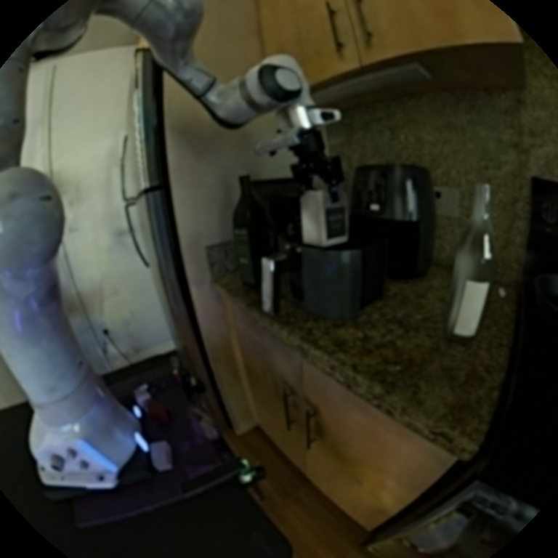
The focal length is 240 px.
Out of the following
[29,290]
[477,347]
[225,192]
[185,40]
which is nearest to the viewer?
[29,290]

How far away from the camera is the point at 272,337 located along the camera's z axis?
1.898 ft

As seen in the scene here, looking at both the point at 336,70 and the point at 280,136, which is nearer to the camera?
the point at 280,136

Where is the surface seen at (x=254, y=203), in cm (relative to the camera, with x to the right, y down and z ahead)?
(-6.2, -19.2, 59.2)

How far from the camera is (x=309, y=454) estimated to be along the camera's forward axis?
0.64m

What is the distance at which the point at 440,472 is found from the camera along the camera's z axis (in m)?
0.24

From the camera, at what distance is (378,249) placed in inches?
18.93

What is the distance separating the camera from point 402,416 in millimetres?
259

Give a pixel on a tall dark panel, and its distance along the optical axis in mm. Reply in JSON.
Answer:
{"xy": [142, 151], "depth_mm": 564}

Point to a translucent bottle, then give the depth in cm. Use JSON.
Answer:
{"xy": [464, 288], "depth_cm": 31.1}

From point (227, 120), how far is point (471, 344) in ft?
2.07

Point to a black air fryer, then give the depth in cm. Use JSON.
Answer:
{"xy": [382, 195], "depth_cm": 55.5}

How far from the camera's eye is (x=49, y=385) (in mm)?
161

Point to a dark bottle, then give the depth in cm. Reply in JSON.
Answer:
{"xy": [248, 239], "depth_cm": 60.0}

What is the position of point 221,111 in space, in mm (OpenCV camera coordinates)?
(-109, -319, 373)

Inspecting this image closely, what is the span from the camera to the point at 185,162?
632mm

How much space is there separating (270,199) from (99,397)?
0.64 metres

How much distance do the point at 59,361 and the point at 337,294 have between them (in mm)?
453

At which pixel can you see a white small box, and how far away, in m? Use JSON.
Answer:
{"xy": [317, 211], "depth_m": 0.501}

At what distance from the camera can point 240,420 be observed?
41.44 inches

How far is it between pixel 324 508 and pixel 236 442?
0.56 metres

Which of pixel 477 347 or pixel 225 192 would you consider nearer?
pixel 477 347
